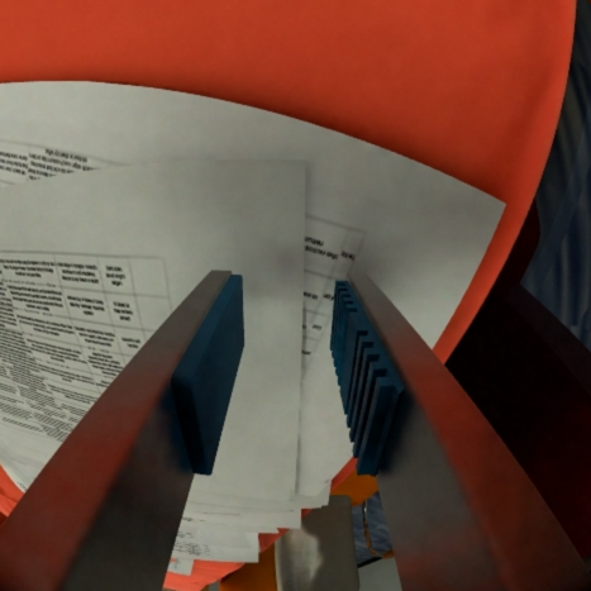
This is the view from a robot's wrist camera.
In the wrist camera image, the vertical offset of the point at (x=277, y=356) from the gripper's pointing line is 30mm down.
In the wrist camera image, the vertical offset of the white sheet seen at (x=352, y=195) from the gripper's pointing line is 31mm up.
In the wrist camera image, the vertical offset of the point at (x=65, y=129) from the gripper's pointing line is 59mm up.
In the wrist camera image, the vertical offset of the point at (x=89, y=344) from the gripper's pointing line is 34mm down.
